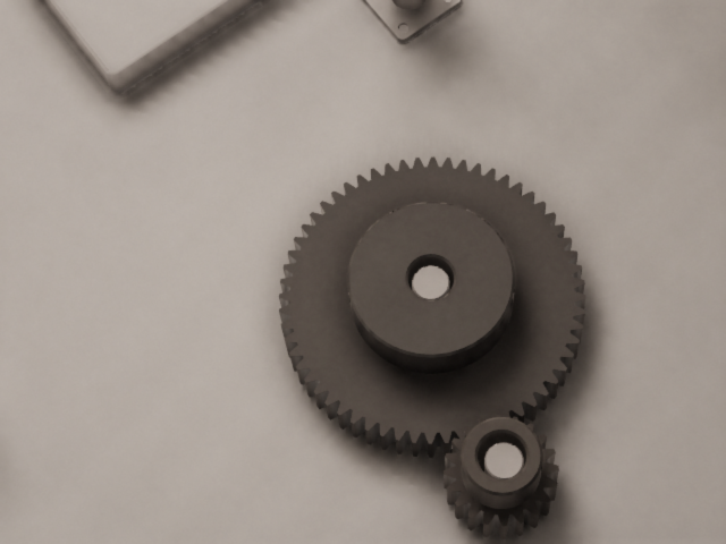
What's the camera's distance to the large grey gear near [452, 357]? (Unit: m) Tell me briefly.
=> The large grey gear near [452, 357] sits about 0.383m away.
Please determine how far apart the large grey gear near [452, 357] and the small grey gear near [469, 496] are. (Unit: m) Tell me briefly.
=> About 0.028m apart.
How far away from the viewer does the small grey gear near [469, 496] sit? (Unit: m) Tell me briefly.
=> 0.381m.
